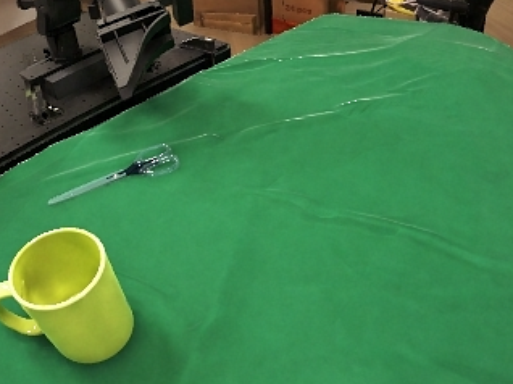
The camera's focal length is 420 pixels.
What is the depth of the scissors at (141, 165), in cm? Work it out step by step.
Real size ≈ 9.0 cm
Edge pixels: (111, 176), (175, 154)
Size in the image = √((175 − 111)² + (176 − 154)²) = 68 px
Depth = focal length × real size / size in the image = 420 × 9.0 / 68 = 55.6 cm
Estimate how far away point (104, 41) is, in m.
0.519
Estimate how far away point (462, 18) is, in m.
1.390
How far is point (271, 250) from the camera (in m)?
0.422
